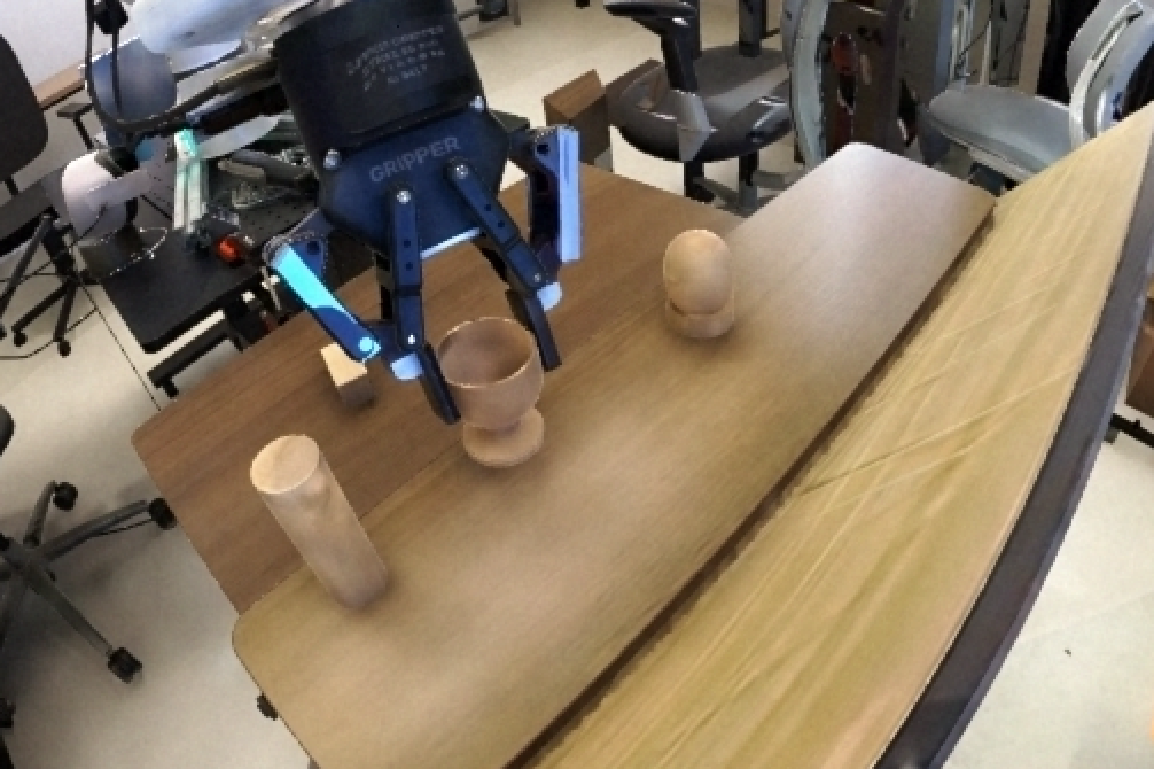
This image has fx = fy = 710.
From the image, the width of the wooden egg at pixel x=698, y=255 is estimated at 4.0 cm.
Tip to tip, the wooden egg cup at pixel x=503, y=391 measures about 7.0 cm.
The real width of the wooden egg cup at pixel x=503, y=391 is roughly 4.1 cm.
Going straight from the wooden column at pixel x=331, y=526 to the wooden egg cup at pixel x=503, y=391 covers 9.0 cm.
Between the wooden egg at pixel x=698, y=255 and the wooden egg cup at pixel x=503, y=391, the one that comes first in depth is the wooden egg cup.
